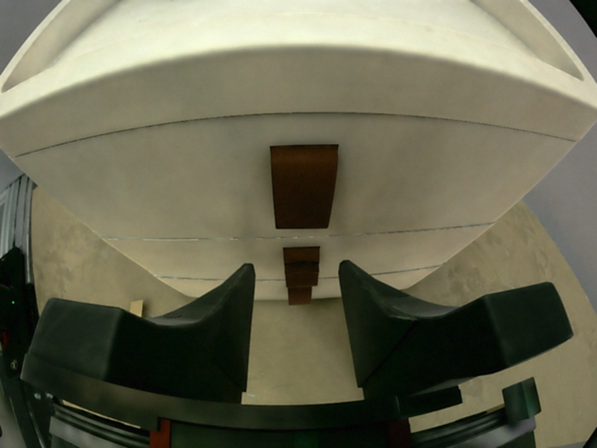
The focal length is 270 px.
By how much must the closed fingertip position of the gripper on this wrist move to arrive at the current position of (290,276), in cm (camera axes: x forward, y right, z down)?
(1.2, -0.5, 1.2)

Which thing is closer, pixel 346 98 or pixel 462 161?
pixel 346 98

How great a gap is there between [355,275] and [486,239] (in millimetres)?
285

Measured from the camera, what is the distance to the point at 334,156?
0.077m

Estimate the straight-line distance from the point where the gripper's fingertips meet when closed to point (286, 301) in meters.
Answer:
0.140

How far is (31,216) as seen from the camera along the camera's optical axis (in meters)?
0.318

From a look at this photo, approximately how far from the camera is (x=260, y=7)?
0.264 feet

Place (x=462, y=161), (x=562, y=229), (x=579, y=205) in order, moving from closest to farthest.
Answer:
1. (x=462, y=161)
2. (x=579, y=205)
3. (x=562, y=229)

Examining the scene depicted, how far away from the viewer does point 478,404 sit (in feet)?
0.685

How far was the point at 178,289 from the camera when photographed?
0.780ft

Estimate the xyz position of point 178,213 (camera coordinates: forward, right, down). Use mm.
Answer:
(108, -51, -5)

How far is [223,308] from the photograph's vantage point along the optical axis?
0.291 feet

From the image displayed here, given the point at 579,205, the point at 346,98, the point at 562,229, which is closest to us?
the point at 346,98

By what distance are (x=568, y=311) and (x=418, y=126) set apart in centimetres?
42.8

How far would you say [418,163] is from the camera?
8.5cm

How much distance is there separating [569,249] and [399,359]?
469 millimetres

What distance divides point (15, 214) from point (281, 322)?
0.532 metres

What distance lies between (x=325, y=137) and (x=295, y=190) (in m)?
0.019

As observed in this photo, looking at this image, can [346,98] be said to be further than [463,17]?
No

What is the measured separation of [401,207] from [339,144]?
50mm

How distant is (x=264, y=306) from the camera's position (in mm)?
266

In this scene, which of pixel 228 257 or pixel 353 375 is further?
pixel 353 375

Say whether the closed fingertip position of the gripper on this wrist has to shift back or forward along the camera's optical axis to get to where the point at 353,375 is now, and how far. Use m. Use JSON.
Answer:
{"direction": "forward", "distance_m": 0.091}

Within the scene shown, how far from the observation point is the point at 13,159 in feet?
0.213

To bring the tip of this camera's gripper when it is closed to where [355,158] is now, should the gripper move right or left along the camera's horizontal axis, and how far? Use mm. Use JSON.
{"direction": "right", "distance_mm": 18}

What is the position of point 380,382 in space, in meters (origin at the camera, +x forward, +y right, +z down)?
(0.083, 0.029, 0.056)

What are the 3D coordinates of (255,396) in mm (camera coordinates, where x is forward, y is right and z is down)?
(225, -42, 165)
